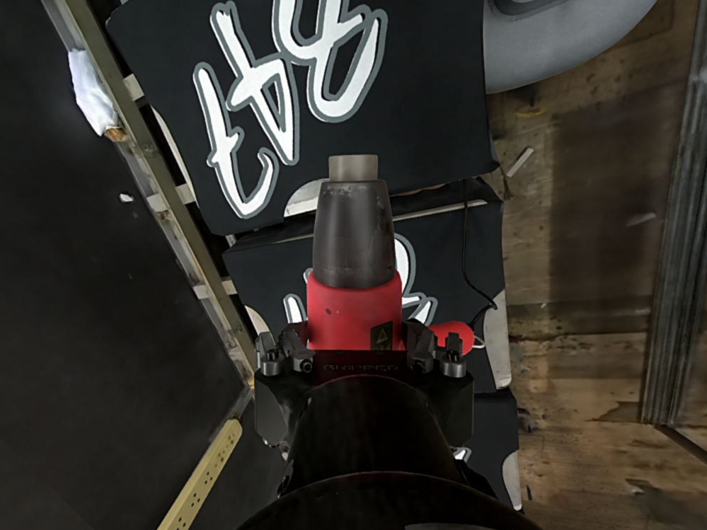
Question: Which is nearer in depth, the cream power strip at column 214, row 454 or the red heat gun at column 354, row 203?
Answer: The red heat gun

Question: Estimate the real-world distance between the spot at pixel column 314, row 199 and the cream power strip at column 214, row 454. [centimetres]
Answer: Roughly 62.3 centimetres

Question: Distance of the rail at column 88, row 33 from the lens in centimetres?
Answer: Roughly 42.4 centimetres

